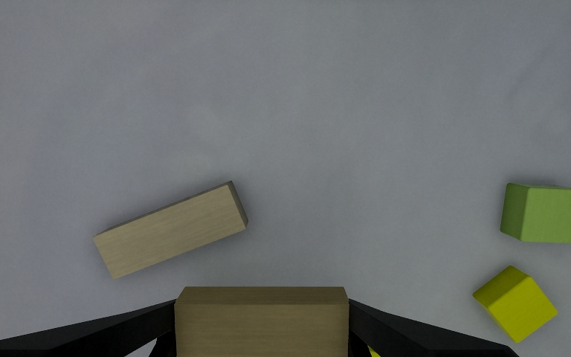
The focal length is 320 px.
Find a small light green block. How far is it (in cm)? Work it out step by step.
Position in the image: (541, 205)
Opposite edges: (535, 241), (537, 183)
Apparent size = sqrt((537 - 535)^2 + (241 - 183)^2) = 58 px
Real size ≈ 3.0 cm
Depth = focal length * real size / apparent size = 320 * 3.0 / 58 = 16.6 cm
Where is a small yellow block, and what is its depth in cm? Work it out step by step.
Position in the image: (517, 305)
Opposite edges: (492, 321), (538, 285)
Apparent size = sqrt((538 - 492)^2 + (321 - 285)^2) = 58 px
Real size ≈ 3.2 cm
Depth = focal length * real size / apparent size = 320 * 3.2 / 58 = 17.7 cm
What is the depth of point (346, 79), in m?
0.16
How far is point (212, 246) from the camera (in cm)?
17.5
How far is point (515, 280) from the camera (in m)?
0.17
